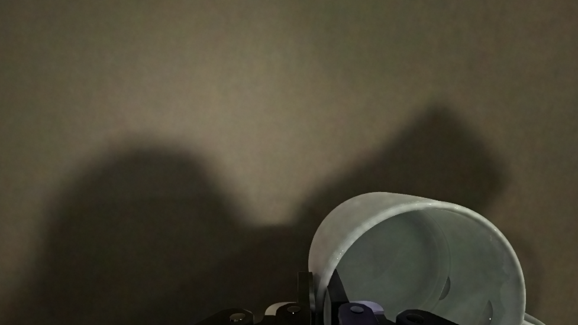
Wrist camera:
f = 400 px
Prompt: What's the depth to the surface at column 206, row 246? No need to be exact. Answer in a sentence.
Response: It's roughly 26 cm from the lens.

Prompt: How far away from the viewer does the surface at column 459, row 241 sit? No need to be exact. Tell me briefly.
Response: Estimated at 20 cm.

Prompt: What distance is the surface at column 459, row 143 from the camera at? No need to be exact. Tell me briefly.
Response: 27 cm from the camera.

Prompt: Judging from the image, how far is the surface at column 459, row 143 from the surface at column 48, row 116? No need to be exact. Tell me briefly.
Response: Roughly 26 cm in a straight line.

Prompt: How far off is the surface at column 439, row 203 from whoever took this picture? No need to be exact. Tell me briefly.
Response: Looks like 16 cm.

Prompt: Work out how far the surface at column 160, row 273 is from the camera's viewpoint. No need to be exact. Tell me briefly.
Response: Approximately 26 cm.

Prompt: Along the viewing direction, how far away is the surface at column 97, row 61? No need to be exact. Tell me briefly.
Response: Somewhere near 24 cm.

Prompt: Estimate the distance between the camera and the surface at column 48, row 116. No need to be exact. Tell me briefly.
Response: 25 cm or so.

